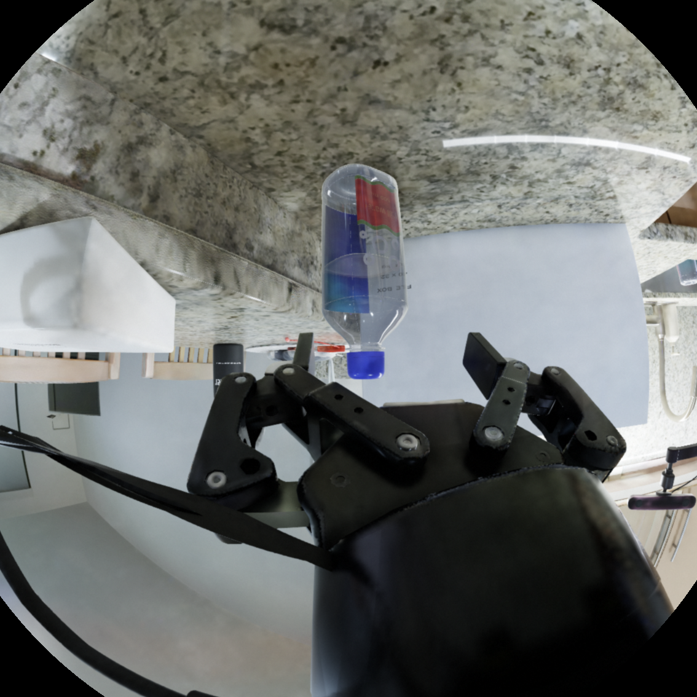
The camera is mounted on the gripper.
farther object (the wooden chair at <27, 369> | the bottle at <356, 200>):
The wooden chair.
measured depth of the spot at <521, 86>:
109 millimetres.
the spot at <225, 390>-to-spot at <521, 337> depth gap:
200 millimetres.
